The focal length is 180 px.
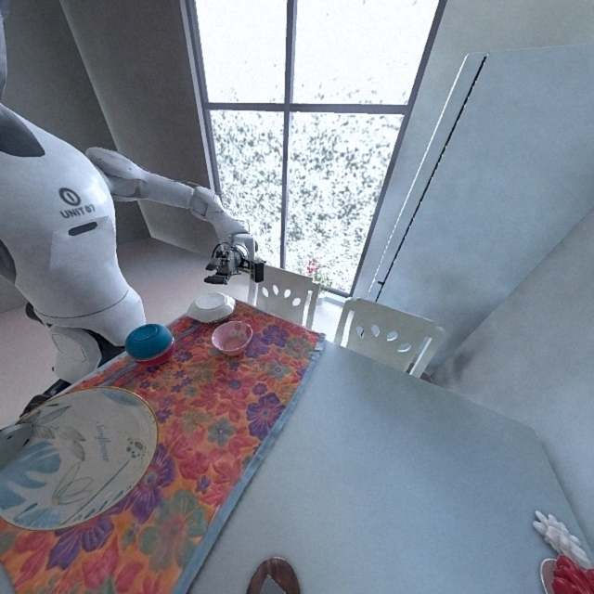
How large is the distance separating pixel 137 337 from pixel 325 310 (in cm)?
174.6

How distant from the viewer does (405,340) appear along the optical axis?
74.1cm

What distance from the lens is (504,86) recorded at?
62.9cm

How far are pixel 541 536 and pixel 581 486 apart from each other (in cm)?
18.0

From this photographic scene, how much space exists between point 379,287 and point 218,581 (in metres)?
1.23

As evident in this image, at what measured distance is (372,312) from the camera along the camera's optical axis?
758 millimetres

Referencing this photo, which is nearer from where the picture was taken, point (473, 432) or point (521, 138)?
point (473, 432)

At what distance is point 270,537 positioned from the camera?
1.208ft

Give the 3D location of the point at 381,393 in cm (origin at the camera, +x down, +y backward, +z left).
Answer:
(32.4, -62.3, -28.7)

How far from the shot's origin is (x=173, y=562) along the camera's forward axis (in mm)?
332

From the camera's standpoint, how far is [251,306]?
0.90 m

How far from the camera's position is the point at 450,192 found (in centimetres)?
81.7

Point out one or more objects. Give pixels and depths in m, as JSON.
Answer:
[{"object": "white round plate", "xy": [62, 455], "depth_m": 0.308}, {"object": "chair", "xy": [400, 323], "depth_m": 0.726}, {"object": "pink bowl", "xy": [240, 334], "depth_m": 0.738}, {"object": "white decoration", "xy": [551, 529], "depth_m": 0.391}, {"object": "white hexagonal bowl", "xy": [203, 304], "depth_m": 0.781}]

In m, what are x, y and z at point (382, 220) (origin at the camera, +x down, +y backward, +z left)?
(-0.660, -1.591, -0.740)

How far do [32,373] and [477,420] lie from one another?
99.72 inches

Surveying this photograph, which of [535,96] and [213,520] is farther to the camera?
[535,96]

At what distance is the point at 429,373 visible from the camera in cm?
134.0

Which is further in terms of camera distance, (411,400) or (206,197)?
(206,197)
